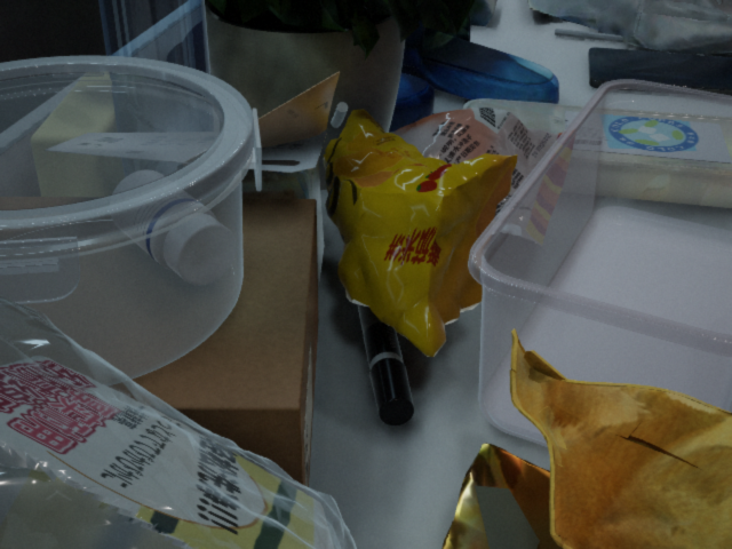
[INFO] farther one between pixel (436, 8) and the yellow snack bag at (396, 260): pixel (436, 8)
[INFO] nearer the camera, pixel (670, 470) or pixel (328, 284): pixel (670, 470)
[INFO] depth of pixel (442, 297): 470mm
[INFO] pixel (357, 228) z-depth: 483mm
